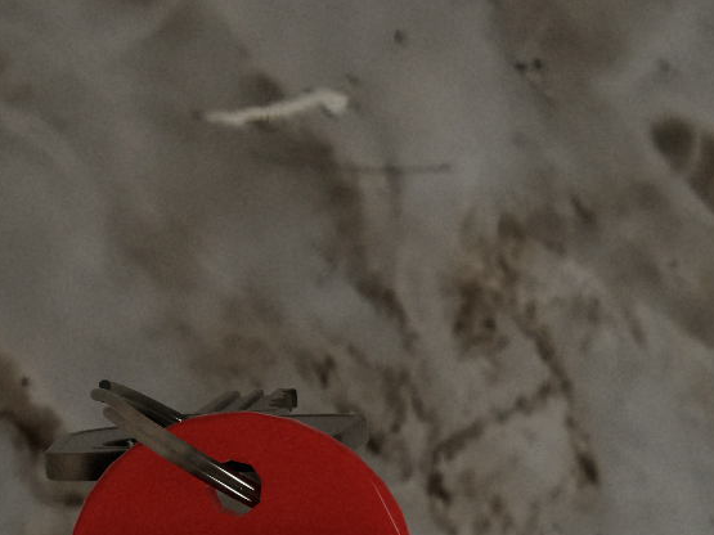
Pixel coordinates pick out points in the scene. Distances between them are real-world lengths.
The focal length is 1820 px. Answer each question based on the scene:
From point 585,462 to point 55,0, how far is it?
0.291 feet

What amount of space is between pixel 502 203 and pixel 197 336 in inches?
1.65

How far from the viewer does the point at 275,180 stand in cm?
23.2

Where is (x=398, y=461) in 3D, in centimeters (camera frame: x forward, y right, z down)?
(23.0, 0.5, 2.5)

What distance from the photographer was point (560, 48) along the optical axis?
0.233 m

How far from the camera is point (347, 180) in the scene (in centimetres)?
23.2

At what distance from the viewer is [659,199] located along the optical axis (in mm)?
232

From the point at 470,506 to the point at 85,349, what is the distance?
0.173 feet

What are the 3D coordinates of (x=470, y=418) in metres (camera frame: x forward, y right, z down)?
(0.231, 0.014, 0.019)

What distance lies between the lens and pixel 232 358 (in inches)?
9.09

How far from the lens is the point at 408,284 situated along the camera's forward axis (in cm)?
23.1

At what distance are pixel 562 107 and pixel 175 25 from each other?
5.0cm

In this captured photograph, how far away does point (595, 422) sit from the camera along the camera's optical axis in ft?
0.758

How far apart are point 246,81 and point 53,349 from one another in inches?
1.64

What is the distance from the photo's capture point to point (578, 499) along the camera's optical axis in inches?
9.08

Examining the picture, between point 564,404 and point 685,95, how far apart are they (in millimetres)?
42

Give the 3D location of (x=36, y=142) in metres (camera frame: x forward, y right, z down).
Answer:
(0.232, -0.041, -0.016)

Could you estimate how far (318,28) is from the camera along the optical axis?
23.2 cm
